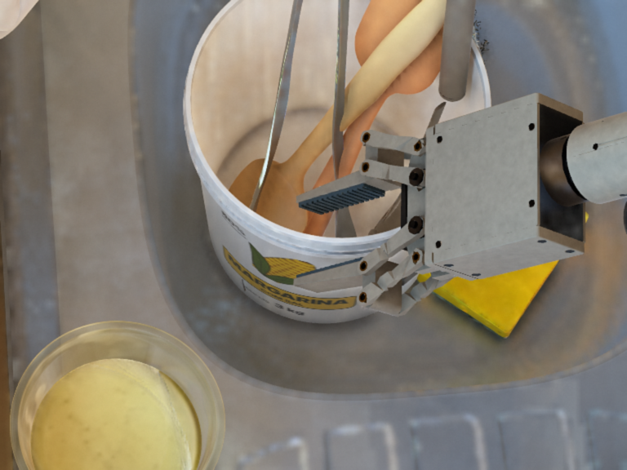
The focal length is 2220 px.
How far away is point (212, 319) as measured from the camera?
1.48 meters

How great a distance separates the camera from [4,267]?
1.32m

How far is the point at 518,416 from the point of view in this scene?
1.35 m

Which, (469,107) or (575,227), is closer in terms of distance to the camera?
(575,227)

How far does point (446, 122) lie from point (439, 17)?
0.406 ft

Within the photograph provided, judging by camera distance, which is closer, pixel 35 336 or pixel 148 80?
pixel 35 336

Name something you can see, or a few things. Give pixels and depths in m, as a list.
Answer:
- light tan spatula (375, 67): 1.368 m

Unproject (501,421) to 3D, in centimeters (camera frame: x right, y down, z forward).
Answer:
(11.4, 11.3, 134.6)

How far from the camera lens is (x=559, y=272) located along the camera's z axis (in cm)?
151.1

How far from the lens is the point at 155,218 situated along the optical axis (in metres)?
1.43

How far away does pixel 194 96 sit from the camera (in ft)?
4.45

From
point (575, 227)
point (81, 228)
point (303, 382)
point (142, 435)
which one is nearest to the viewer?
point (575, 227)

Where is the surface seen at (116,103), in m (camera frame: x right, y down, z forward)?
(-0.125, -0.084, 1.408)

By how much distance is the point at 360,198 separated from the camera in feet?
4.25

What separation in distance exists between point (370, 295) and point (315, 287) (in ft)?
0.21

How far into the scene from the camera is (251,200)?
1475 mm

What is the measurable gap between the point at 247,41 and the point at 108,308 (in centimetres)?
19.5

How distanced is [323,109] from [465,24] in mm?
246
